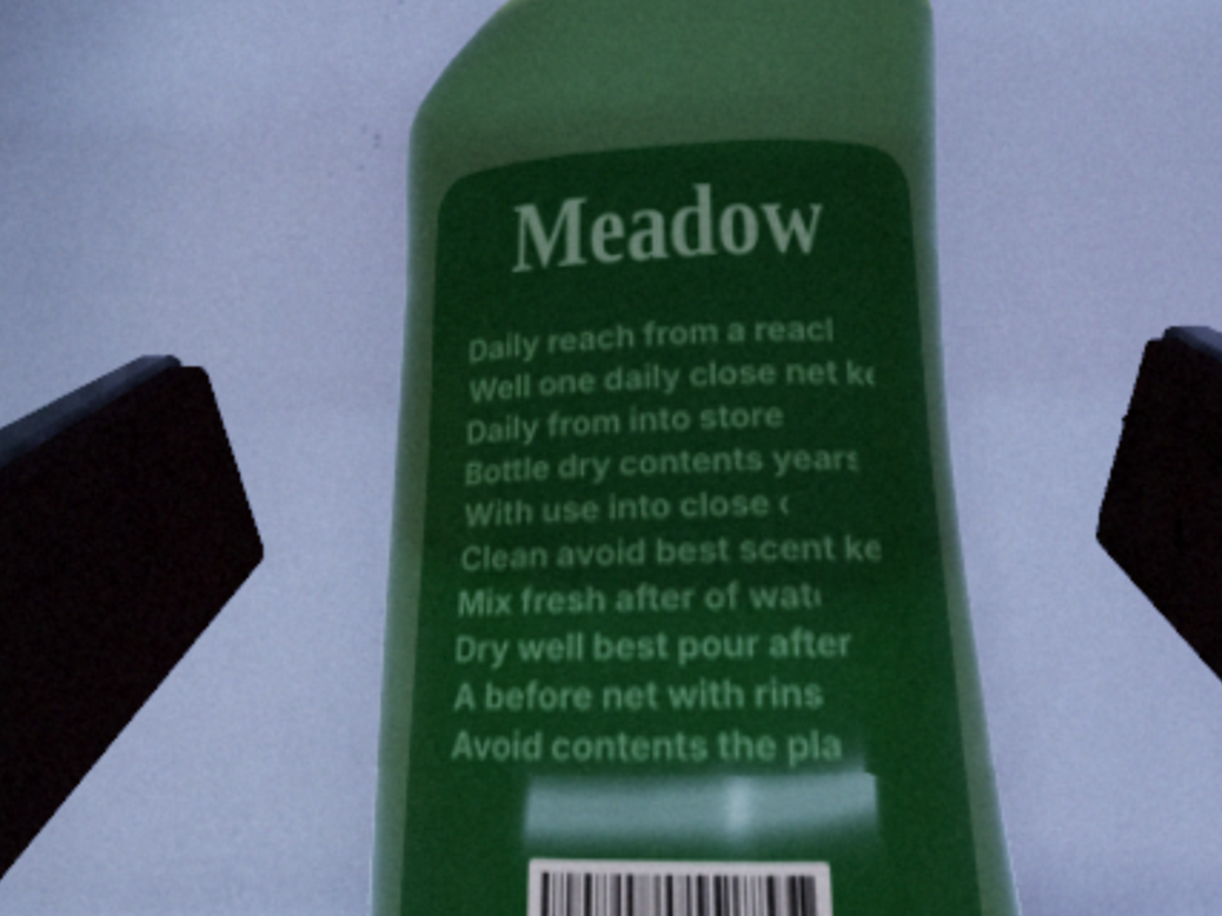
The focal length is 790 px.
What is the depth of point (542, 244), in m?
0.102
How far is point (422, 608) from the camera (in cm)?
9.7
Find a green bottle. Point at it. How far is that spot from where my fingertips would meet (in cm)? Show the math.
Where the fingertips would meet: at (666, 454), depth ≈ 7.6 cm
Green bottle: at (725, 90), depth ≈ 10.3 cm
Forward = object depth − fingertip depth = 10.3 − 7.6 = 2.7 cm
Right of the fingertips ≈ 0.8 cm
Down from the fingertips ≈ -4.9 cm
Total distance = √(forward² + right² + down²) = √(2.7² + 0.8² + (-4.9)²) = 5.7 cm
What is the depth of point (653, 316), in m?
0.098
